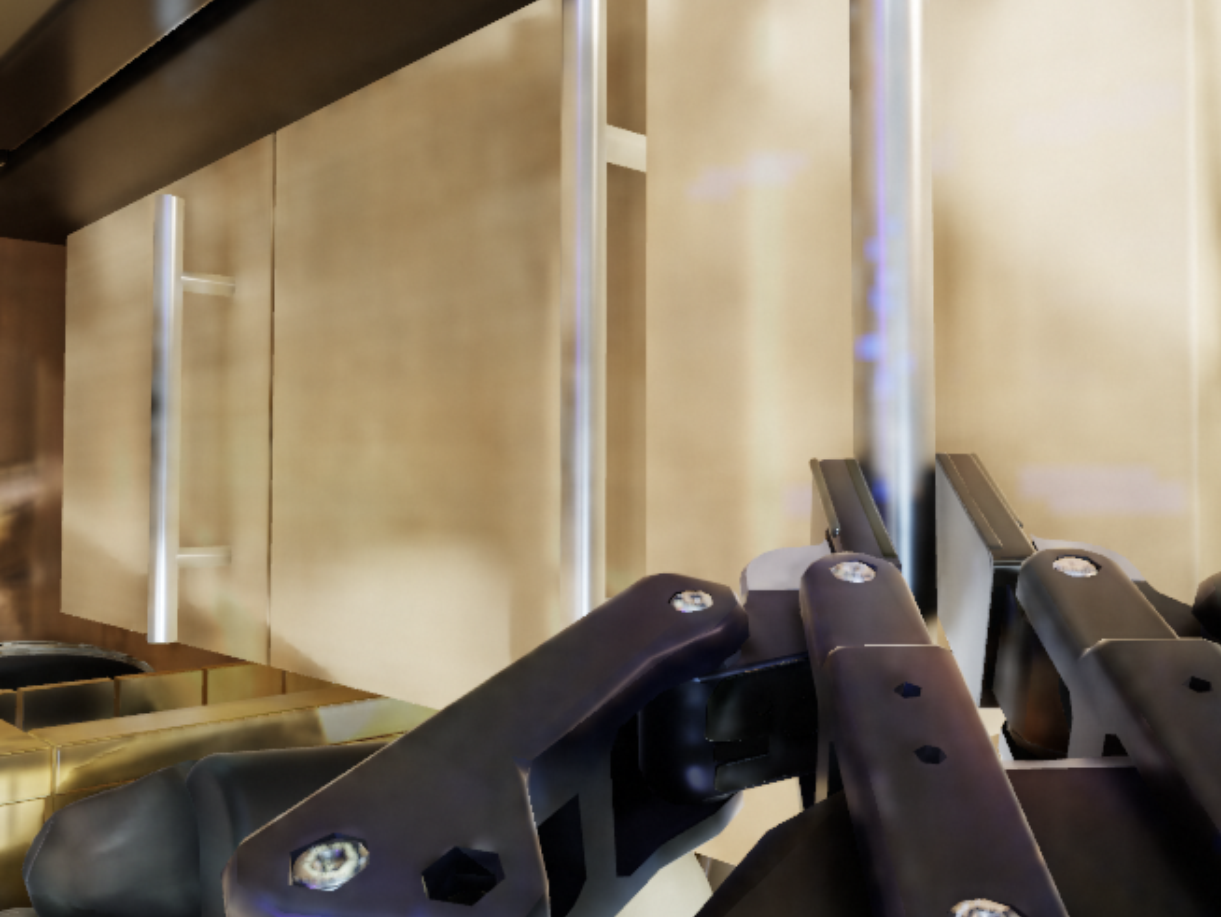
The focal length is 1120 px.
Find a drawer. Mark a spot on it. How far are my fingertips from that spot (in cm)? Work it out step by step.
Where the fingertips would meet: at (889, 518), depth ~ 17.1 cm
Drawer: at (133, 366), depth ~ 60.8 cm
Forward = object depth - fingertip depth = 60.8 - 17.1 = 43.7 cm
Right of the fingertips ~ -34.4 cm
Down from the fingertips ~ -5.6 cm
Total distance = sqrt(forward**2 + right**2 + down**2) = sqrt(43.7**2 + (-34.4)**2 + (-5.6)**2) = 55.9 cm
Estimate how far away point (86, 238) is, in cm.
66.8
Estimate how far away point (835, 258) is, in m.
0.215
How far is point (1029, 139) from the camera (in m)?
0.187
